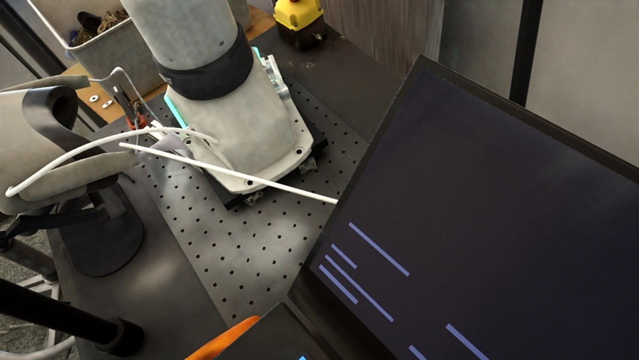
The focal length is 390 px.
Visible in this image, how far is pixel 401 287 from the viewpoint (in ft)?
0.94

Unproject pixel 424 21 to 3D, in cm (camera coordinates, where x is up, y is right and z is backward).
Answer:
(33.5, 22.2, -82.4)

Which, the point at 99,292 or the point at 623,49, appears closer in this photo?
the point at 99,292

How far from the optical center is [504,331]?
9.65 inches

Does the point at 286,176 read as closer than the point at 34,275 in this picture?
Yes

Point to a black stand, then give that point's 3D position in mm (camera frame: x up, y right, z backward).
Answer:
(85,235), at (-83, -350, -582)

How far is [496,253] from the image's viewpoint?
24.5 centimetres

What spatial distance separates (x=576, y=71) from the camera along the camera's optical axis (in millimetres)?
807

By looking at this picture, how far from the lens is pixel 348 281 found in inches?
12.45

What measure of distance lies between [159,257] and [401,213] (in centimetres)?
39.9

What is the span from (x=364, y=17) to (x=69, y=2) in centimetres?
71.9

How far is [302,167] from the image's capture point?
56.4 centimetres

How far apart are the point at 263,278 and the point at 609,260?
37.5 centimetres

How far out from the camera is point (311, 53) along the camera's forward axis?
0.74 meters

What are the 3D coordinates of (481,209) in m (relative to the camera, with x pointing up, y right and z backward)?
(-0.019, 0.103, -0.248)

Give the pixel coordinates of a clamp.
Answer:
(129, 111)

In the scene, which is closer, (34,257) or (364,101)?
(364,101)

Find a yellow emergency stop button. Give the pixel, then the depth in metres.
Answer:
(296, 20), 0.703 metres

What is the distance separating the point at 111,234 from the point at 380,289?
1.478 feet

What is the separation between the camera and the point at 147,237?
0.57 meters
